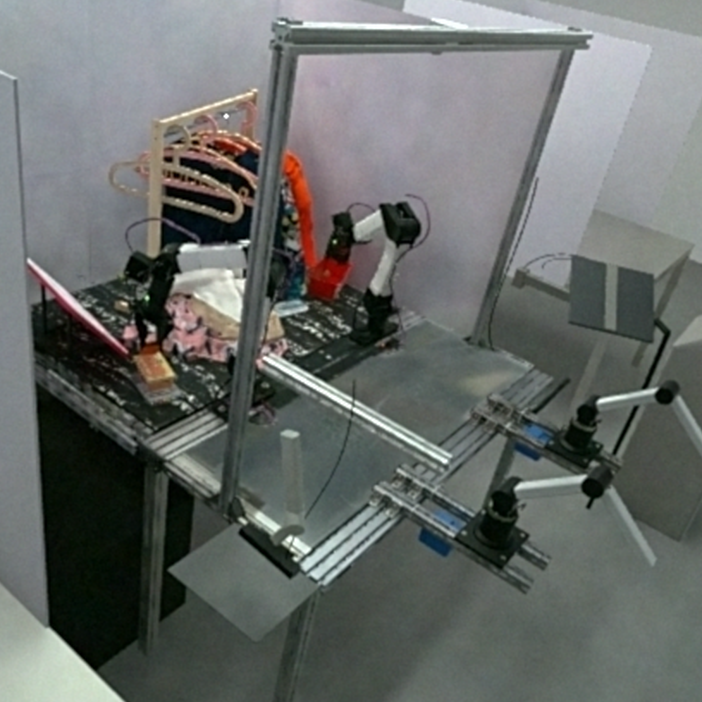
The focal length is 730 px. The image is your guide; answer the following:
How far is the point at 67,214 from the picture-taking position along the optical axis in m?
2.182

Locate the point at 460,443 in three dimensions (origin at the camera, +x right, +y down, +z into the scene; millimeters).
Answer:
(300, 254, 2007)

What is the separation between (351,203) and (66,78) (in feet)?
3.339

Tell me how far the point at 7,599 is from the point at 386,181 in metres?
1.731

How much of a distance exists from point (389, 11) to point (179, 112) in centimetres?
73.4

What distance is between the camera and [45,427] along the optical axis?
2.161m

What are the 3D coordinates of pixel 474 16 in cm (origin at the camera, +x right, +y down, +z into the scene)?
(49.2, -134.1, 296.9)

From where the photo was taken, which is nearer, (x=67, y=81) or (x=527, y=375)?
(x=67, y=81)

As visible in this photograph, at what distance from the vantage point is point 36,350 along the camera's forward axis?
1997mm

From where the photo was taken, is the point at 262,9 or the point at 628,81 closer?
the point at 262,9

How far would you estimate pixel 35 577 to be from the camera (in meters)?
1.210

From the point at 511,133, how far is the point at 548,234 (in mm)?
966

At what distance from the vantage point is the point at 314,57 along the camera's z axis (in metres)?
2.490

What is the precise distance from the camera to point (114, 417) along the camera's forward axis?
185.2 centimetres

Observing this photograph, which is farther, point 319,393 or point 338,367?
point 338,367

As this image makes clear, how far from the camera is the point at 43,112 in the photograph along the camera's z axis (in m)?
1.976

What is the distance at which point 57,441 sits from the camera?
2.119 metres
